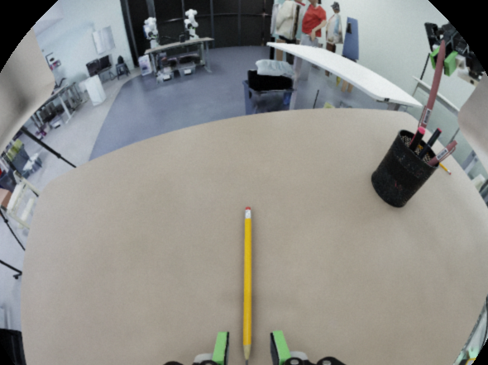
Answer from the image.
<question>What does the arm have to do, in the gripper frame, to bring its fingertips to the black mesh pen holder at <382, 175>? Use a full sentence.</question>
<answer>Measured from the fingertips in the gripper's own frame, the black mesh pen holder at <382, 175> lies 0.213 m to the right, 0.164 m up and 0.104 m forward.</answer>
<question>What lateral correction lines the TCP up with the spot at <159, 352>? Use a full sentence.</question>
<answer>The TCP must translate sideways to align with the spot at <159, 352>, by 0.092 m to the left.</answer>
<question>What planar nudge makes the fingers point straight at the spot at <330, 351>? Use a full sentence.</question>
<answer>Aligning the claw with the spot at <330, 351> in the gripper's own frame takes 0.086 m to the right and 0.042 m down.</answer>
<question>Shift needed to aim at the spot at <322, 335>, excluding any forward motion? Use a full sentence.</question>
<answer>Depth aside, aligning with the spot at <322, 335> needs a move of 0.077 m to the right and 0.025 m down.</answer>
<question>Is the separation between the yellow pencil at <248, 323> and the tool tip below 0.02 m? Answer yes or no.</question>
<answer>no</answer>
